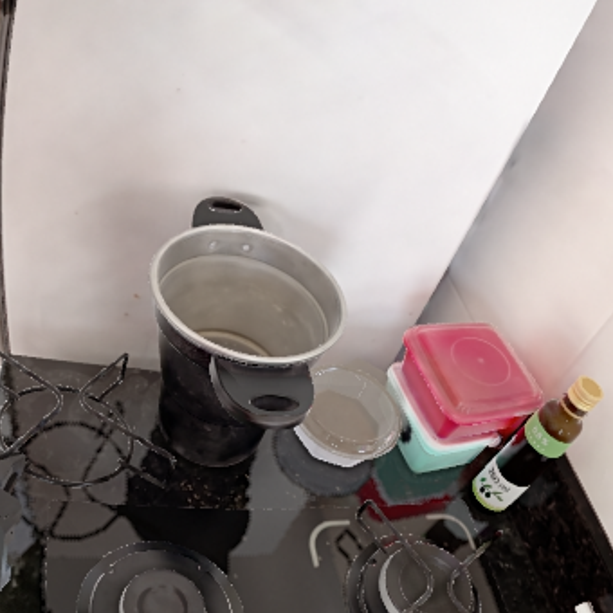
How far is the dark olive oil bottle at 509,482 from where the picture was taken?
Options: 304 millimeters | 558 millimeters | 1024 millimeters | 1879 millimeters
558 millimeters
What's the distance from my viewpoint to the black metal grate at 168,476?
Options: 1051 millimeters | 692 millimeters | 1597 millimeters | 455 millimeters
455 millimeters
How far back from the lens is the point at 292,512?
Options: 2220 millimeters | 532 millimeters | 1087 millimeters | 4537 millimeters
532 millimeters
